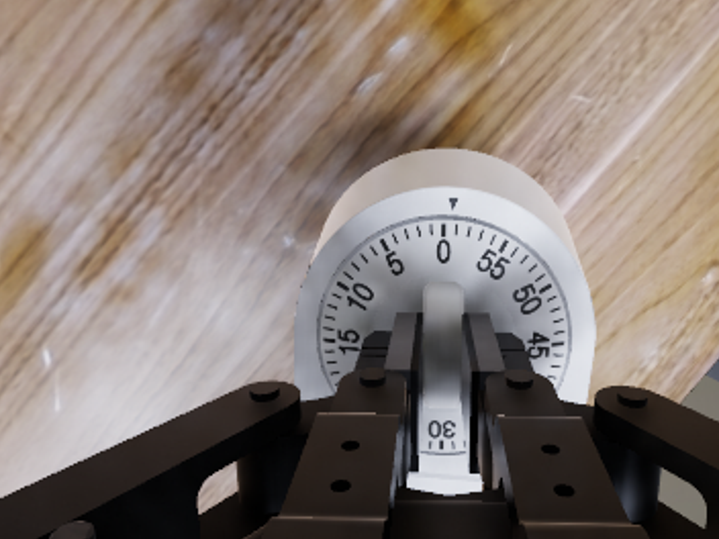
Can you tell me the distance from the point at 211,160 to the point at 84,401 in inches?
3.93

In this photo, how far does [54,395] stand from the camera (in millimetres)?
242

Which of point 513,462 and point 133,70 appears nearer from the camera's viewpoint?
point 513,462

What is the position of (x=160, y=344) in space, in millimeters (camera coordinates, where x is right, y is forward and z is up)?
(-73, 245, -28)

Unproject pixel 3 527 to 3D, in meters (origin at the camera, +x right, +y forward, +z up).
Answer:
(-0.042, 0.081, -0.031)

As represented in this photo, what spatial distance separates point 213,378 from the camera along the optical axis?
0.251 m

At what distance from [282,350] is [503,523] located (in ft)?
0.594

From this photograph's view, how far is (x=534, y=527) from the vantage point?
65 mm

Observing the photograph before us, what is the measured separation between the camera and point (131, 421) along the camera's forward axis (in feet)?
0.817

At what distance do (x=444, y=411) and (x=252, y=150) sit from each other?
4.81 inches

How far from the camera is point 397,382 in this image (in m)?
0.115

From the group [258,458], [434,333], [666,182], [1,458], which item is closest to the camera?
[258,458]

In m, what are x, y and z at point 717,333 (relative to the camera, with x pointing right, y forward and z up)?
(0.165, 0.286, -0.030)

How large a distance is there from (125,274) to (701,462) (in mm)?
201

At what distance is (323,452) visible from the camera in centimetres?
8.4

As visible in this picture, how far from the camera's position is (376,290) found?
16.0 cm

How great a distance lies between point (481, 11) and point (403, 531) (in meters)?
0.209

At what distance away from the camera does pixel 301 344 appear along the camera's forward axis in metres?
0.169

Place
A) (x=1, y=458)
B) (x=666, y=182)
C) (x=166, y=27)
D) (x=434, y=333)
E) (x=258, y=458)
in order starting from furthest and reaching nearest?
(x=666, y=182) → (x=1, y=458) → (x=166, y=27) → (x=434, y=333) → (x=258, y=458)

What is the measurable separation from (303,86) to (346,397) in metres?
0.152

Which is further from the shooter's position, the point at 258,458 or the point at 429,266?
the point at 429,266

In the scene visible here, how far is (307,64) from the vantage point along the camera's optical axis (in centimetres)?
23.2

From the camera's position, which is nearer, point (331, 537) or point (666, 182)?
point (331, 537)
